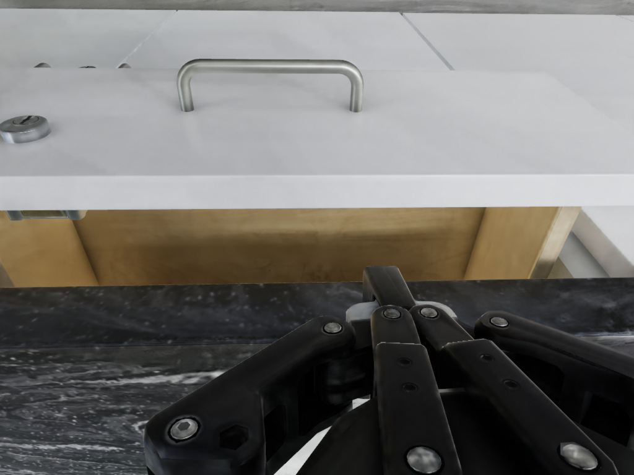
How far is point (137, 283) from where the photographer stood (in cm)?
37.8

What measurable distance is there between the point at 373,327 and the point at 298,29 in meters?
0.673

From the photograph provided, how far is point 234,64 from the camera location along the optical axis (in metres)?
0.241

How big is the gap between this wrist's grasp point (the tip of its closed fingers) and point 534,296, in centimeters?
10.0

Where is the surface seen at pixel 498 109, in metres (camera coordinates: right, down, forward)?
(0.113, -0.080, 0.269)

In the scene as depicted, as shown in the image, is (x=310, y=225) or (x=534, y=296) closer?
(x=534, y=296)

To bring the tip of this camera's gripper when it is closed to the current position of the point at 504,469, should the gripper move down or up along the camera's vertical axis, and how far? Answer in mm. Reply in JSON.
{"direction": "down", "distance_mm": 21}

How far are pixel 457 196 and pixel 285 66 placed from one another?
0.119 metres

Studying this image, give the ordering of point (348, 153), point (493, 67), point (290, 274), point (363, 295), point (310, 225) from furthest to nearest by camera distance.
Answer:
1. point (493, 67)
2. point (290, 274)
3. point (310, 225)
4. point (348, 153)
5. point (363, 295)

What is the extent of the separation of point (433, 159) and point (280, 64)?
0.332 ft

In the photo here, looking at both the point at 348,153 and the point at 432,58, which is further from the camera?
the point at 432,58

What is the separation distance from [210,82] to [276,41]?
0.379 metres

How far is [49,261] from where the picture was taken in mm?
303

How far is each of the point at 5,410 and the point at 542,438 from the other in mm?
254

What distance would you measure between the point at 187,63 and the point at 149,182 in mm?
83

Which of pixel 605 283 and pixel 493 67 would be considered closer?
pixel 605 283

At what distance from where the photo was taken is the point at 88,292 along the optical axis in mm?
219

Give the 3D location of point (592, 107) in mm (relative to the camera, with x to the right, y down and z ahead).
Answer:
(175, -83, 274)

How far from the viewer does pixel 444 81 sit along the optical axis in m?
0.307

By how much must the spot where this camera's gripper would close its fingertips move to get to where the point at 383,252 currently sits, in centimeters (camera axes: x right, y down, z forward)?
(3.2, -0.7, 19.5)

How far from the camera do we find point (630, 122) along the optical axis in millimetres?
418

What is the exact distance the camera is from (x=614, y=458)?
7.9 centimetres

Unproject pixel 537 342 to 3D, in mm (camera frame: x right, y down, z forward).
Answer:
(57, 27, 111)

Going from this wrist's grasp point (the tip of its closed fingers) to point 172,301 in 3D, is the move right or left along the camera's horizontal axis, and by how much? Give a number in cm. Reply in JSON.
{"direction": "left", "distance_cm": 9.7}

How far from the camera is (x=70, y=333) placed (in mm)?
198

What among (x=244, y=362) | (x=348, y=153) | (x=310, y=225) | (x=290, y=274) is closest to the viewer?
(x=244, y=362)

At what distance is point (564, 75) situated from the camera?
1.739 feet
